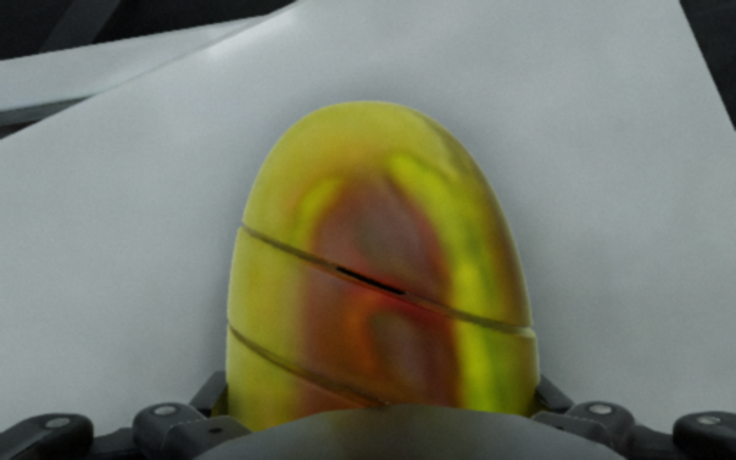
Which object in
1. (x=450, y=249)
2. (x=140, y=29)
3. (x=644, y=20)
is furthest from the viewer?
(x=140, y=29)

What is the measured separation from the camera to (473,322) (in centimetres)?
14.8

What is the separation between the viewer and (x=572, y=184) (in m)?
0.194

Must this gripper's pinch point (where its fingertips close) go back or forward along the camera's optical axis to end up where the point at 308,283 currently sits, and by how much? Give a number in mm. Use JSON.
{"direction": "back", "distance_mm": 41}

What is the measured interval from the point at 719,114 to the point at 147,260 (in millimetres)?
172

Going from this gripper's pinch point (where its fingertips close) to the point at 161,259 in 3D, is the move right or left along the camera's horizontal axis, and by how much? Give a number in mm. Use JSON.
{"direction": "left", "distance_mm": 63}

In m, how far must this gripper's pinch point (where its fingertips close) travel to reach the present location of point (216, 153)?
0.083

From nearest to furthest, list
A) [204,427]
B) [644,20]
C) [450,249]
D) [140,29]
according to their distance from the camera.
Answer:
[204,427]
[450,249]
[644,20]
[140,29]

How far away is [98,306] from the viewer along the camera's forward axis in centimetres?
19.6

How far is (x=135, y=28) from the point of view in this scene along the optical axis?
1235 mm

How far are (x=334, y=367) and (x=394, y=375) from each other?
0.013m

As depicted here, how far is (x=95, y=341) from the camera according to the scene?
0.197 meters

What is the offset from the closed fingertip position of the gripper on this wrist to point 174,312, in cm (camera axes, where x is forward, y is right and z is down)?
(1.2, -6.0, -2.2)

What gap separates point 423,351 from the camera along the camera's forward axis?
0.143m

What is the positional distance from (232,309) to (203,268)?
4.4 centimetres

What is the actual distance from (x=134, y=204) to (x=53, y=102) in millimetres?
93

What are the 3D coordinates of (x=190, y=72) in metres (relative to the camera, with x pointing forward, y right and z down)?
(0.193, -0.051, -0.046)

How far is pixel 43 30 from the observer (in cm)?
123.7

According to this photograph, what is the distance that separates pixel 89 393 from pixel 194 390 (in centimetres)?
3.1

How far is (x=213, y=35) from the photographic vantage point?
10.07 inches

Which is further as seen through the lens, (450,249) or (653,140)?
(653,140)

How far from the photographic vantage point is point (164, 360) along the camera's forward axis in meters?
0.197

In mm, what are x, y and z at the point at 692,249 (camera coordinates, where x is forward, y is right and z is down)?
(194, 94, 6)

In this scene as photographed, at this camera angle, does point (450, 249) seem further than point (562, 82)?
No

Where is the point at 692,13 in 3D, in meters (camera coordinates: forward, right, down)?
(1.224, 0.596, -0.398)

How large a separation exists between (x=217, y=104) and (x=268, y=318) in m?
0.076
